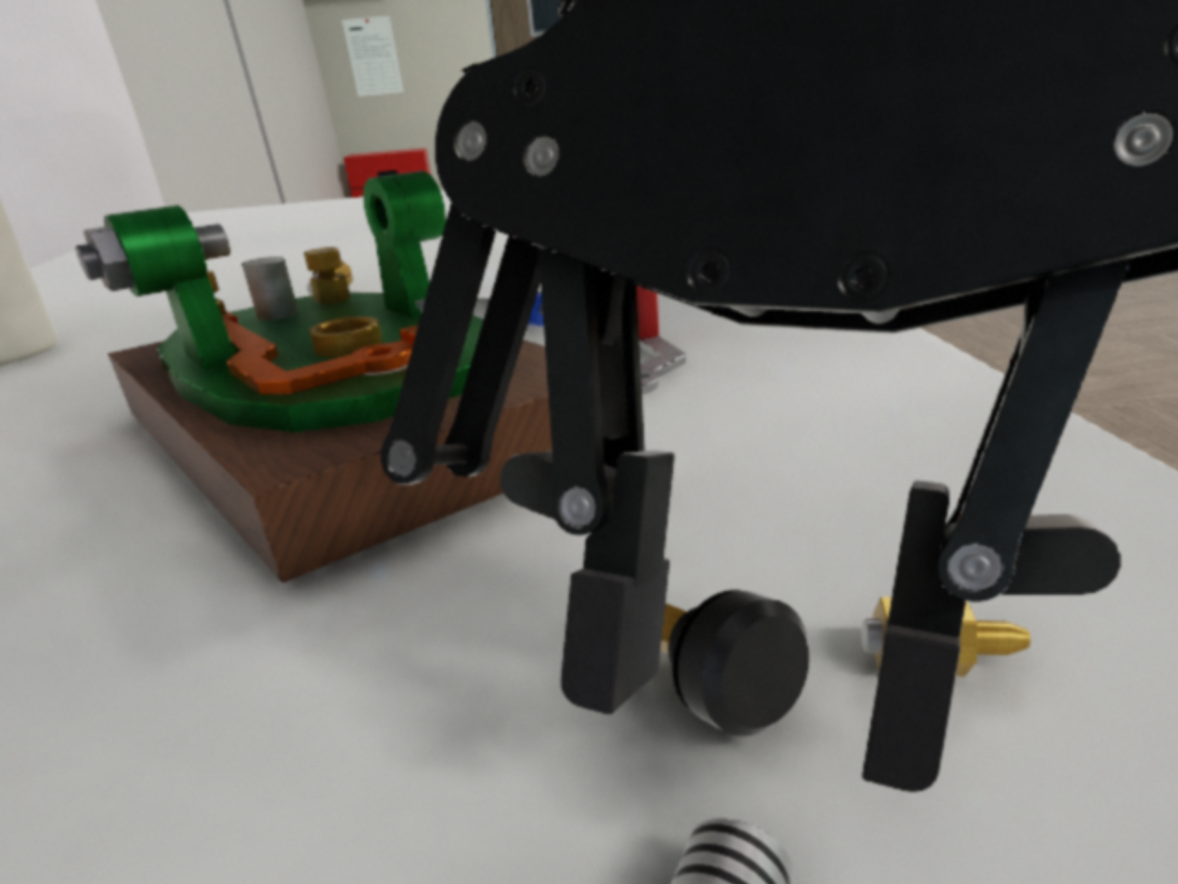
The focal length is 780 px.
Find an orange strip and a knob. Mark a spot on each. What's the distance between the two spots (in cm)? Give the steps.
Orange strip: at (257, 363), depth: about 24.3 cm
Knob: at (750, 679), depth: about 13.9 cm
Difference across the image: about 15.7 cm
Depth difference = 24.3 - 13.9 = 10.4 cm
Distance = sqrt(difference across the image^2 + depth difference^2) = sqrt(15.7^2 + 10.4^2) = 18.8 cm
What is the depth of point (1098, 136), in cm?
6.9
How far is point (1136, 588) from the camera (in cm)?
18.1
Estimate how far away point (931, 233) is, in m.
0.08
